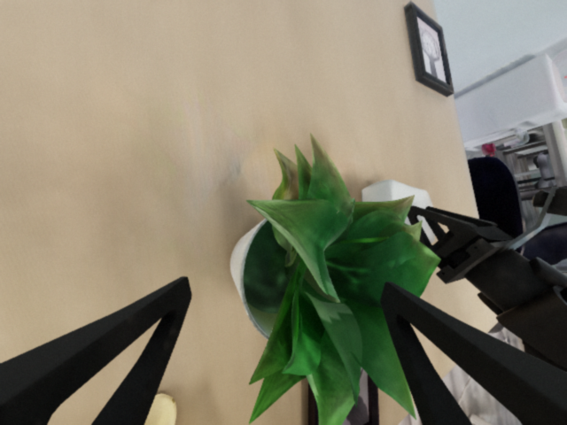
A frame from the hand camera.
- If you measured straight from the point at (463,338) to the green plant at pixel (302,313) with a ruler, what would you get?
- 81 millimetres
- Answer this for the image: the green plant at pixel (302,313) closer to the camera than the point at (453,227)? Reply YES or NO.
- YES
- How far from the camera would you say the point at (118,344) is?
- 61 millimetres
